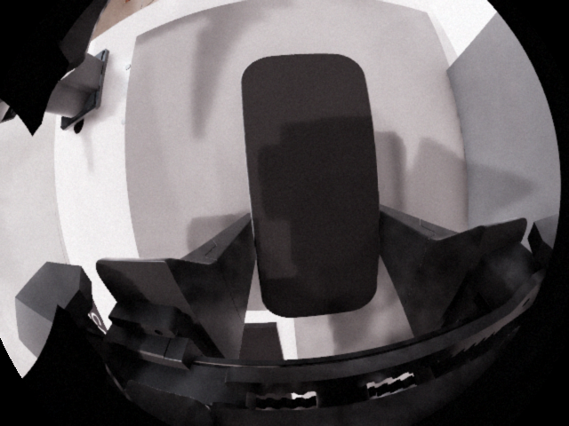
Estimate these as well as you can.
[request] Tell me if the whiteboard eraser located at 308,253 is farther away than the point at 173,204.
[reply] no
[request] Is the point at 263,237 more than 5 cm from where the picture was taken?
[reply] yes
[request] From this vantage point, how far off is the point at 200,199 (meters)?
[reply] 0.121 m
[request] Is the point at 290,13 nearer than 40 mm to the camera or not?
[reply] no
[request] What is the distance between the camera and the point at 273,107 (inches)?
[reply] 3.2 in
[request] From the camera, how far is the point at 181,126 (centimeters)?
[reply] 11.5 cm
